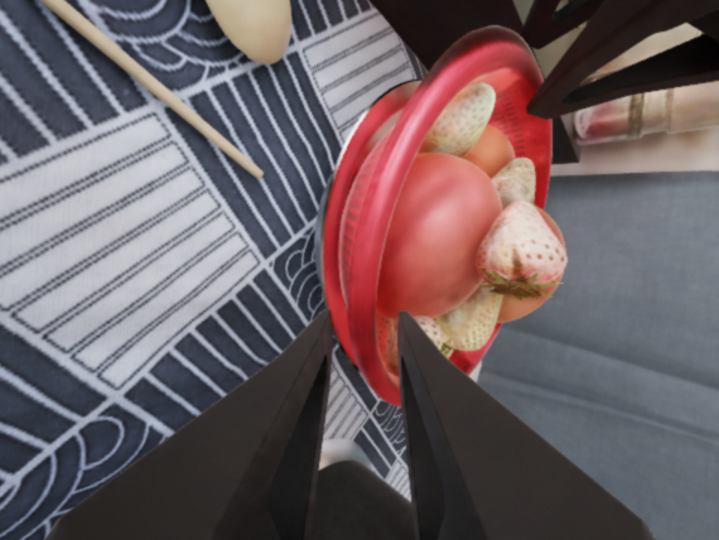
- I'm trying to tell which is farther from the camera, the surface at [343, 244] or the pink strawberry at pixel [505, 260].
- The surface at [343, 244]
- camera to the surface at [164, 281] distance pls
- About 0.128 metres
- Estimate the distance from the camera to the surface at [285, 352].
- About 0.076 metres
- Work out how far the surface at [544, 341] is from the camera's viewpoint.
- About 0.333 metres
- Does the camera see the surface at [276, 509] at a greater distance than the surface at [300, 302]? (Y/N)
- N
